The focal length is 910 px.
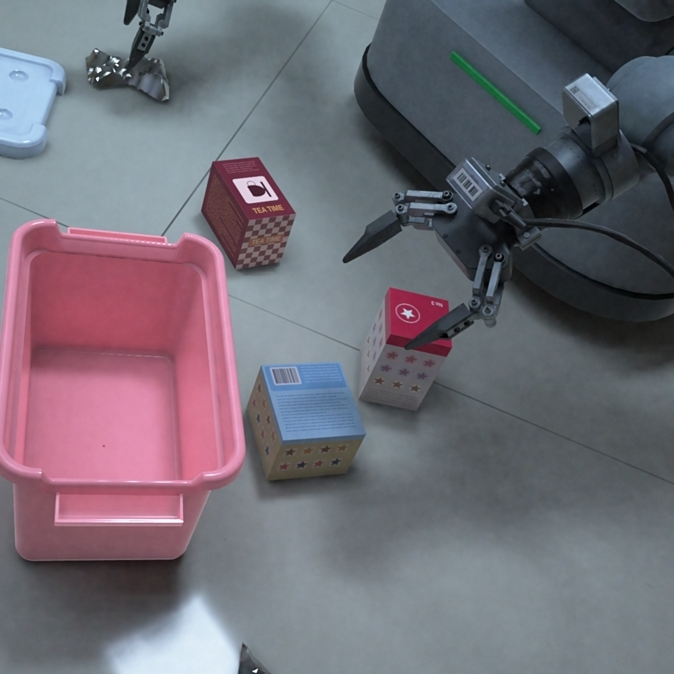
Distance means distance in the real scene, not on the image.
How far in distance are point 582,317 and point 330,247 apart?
34.5 centimetres

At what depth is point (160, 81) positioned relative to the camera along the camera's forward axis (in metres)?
1.240

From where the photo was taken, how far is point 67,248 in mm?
832

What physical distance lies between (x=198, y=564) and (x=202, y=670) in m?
0.096

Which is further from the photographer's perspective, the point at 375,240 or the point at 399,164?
the point at 399,164

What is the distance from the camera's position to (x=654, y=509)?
1.011m

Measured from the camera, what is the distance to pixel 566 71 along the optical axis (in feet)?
3.527

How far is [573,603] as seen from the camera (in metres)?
0.898

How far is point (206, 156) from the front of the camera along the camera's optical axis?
3.948 feet

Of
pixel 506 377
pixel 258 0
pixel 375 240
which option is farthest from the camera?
pixel 258 0

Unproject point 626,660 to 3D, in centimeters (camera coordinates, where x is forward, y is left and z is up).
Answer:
(87.1, -27.6, -30.9)

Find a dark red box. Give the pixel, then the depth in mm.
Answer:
(253, 231), 1037 mm

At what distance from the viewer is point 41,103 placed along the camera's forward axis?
3.774 feet

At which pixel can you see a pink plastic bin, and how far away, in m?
(137, 307), 0.900 m

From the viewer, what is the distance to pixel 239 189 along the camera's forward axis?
3.450ft

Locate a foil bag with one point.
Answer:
(116, 69)

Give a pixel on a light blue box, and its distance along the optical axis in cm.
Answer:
[320, 407], 88.2 cm

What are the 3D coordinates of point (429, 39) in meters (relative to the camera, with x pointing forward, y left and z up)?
(1.146, -0.116, 0.373)

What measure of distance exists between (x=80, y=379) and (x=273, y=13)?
0.843 metres

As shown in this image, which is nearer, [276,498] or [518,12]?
[276,498]

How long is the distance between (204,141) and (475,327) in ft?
1.441
